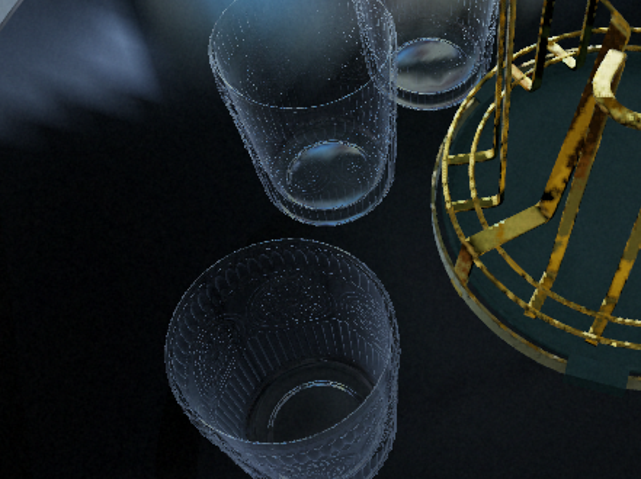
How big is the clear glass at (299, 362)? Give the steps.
Real size ~ 9.9 cm
Opposite edges: (199, 276), (392, 443)
Apparent size = sqrt((392 - 199)**2 + (443 - 276)**2) = 255 px
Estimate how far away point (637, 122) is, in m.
0.234
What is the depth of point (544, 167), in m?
0.428
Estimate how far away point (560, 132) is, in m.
0.439
